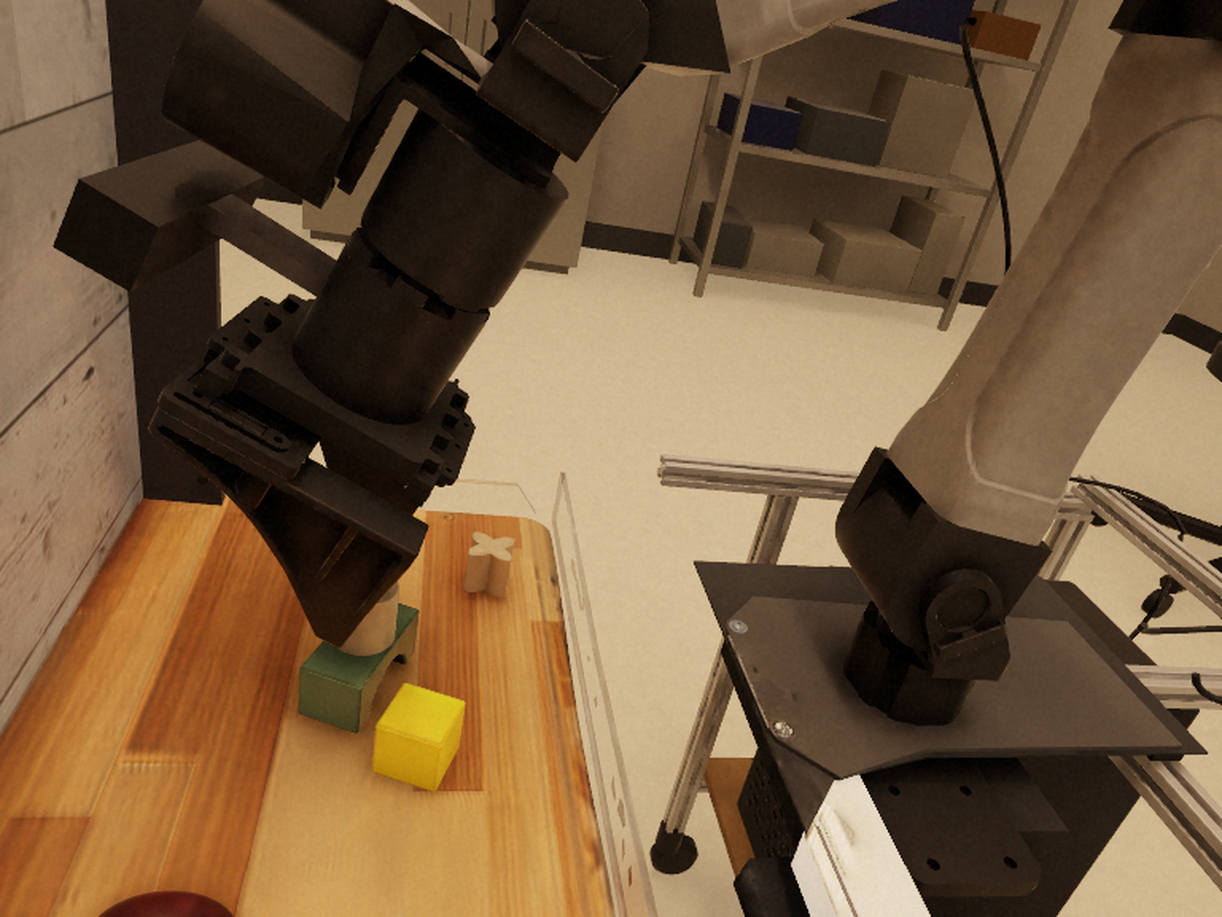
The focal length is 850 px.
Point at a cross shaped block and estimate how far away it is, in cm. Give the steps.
Position in the image: (490, 558)
Opposite edges: (484, 588), (493, 538)
Size in pixels = sqrt((493 - 484)^2 + (588 - 538)^2) = 51 px
Actual size ≈ 3.0 cm
Distance from the camera = focal length * actual size / size in pixels = 850 * 3.0 / 51 = 50.0 cm
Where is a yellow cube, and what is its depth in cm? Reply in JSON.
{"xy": [408, 753], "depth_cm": 36.0}
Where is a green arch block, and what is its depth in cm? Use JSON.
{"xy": [338, 678], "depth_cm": 37.4}
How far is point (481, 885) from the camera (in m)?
0.334
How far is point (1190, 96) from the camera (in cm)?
29.2
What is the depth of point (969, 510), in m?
0.358
